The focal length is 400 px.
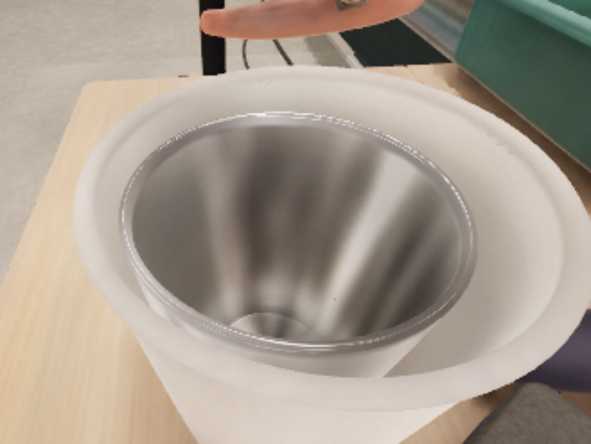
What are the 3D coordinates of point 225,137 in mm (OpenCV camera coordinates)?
(-21, -23, 110)

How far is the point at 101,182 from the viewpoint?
2.95 inches

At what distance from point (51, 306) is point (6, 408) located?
4.6cm

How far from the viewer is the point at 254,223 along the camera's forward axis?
0.435ft

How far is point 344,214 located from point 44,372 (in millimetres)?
132

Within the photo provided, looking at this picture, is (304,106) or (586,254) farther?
(304,106)

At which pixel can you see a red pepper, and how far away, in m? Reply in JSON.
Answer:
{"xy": [318, 20], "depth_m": 0.243}

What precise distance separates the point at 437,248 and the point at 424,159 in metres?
0.021

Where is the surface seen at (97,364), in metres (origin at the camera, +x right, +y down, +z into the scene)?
(-0.082, 0.058, 0.152)

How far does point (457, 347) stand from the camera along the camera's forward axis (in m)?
0.098

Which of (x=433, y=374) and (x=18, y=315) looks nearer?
(x=433, y=374)

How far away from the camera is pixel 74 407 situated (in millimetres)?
138

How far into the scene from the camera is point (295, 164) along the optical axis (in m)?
0.122

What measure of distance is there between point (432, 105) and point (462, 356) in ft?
0.197

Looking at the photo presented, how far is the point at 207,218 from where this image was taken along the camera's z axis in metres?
0.120

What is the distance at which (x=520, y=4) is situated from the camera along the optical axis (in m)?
0.301

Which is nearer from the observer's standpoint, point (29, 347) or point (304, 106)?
point (304, 106)

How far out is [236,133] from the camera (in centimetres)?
11.1
